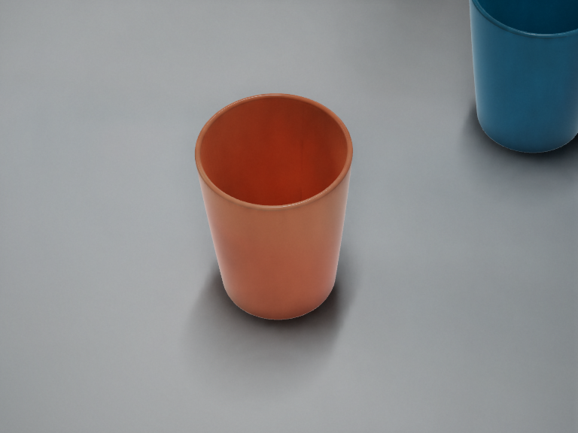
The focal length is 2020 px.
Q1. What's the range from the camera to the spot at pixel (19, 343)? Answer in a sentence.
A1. The z-distance from the camera to the spot at pixel (19, 343) is 21.6 inches.

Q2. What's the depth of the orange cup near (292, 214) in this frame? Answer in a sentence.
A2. The camera is separated from the orange cup near (292, 214) by 20.2 inches.

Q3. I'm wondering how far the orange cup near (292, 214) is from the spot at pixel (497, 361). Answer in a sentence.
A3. A string stretched from the spot at pixel (497, 361) to the orange cup near (292, 214) would measure 2.9 inches.

